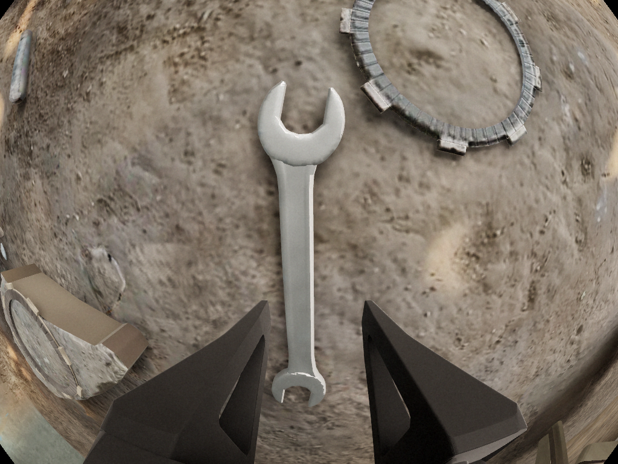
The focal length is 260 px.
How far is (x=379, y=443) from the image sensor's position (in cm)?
6.7

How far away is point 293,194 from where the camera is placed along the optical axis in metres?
0.125

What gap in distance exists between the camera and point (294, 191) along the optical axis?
12.5 cm

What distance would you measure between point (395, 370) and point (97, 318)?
21.2cm

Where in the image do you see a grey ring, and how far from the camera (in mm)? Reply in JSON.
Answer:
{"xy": [356, 28], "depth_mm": 100}

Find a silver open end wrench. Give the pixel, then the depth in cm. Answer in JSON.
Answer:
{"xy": [277, 141], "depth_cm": 11.8}

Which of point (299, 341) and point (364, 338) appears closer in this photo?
point (364, 338)

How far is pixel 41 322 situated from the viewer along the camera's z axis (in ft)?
0.360

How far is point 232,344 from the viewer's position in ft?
0.217

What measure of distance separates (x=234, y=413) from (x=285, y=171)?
4.24 inches

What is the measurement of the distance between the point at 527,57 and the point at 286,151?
0.518ft

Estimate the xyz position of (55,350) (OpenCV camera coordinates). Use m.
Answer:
(-0.198, 0.092, 0.116)

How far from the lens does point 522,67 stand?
0.303ft

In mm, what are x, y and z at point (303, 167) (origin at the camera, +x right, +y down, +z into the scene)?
(-2, -31, 122)

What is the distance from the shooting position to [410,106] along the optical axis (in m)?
0.108

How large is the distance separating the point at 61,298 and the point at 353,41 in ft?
0.923

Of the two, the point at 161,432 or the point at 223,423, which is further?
the point at 223,423

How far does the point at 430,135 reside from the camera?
0.110 m

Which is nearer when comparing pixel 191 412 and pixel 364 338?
pixel 191 412
